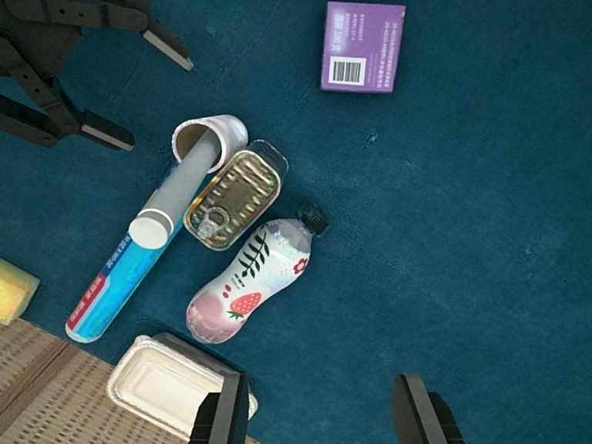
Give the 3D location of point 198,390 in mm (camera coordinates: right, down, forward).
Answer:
(-132, 227, 431)

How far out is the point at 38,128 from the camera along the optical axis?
0.22m

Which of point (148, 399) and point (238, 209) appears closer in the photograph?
point (238, 209)

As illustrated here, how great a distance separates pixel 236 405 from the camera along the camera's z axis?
98 mm

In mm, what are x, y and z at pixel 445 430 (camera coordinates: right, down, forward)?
(45, 62, 95)

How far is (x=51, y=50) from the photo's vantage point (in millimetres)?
195

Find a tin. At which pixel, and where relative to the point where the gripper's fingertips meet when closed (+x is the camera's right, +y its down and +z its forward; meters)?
(281,169), offset (-0.023, -0.113, 0.199)

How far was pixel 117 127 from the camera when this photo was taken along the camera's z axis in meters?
0.26

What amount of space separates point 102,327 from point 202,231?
229 mm

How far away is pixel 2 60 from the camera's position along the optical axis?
0.18 meters

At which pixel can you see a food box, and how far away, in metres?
(198, 357), 0.437 metres

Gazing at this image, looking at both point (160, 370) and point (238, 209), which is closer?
point (238, 209)

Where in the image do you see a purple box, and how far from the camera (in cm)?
(352,58), 29.7 cm

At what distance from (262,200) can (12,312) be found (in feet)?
1.27

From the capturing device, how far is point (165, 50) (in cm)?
22.1

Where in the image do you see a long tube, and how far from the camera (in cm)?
(174, 196), 19.6 cm

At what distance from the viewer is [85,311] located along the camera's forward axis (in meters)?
0.39

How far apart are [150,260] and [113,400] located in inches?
8.92

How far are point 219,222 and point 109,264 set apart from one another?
172 millimetres

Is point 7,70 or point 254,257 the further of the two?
point 254,257

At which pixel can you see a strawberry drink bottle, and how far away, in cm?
[279, 260], 32.7 cm

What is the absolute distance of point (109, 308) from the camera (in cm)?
39.2
